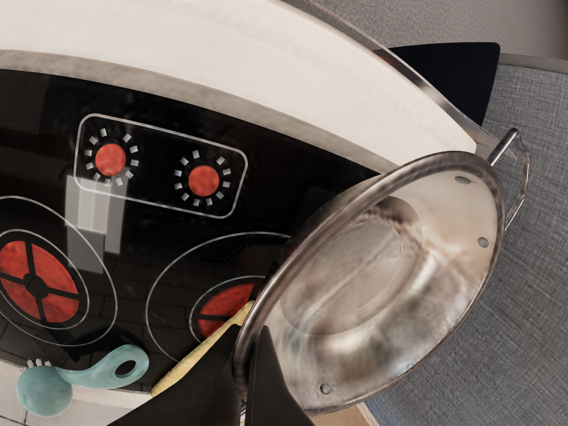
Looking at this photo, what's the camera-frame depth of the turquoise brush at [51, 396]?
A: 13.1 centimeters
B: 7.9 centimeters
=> B: 7.9 centimeters
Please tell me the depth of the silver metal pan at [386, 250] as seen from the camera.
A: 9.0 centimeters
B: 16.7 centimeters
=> A: 9.0 centimeters
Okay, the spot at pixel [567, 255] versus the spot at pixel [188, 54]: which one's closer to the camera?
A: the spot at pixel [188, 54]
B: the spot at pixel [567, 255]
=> A: the spot at pixel [188, 54]
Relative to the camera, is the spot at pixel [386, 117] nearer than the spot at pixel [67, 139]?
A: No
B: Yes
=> A: No
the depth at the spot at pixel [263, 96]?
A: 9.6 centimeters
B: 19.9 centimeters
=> A: 9.6 centimeters
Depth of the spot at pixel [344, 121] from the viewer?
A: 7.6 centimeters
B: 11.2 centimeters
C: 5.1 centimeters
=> B: 11.2 centimeters
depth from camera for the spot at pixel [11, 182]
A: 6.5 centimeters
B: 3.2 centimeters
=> A: 6.5 centimeters
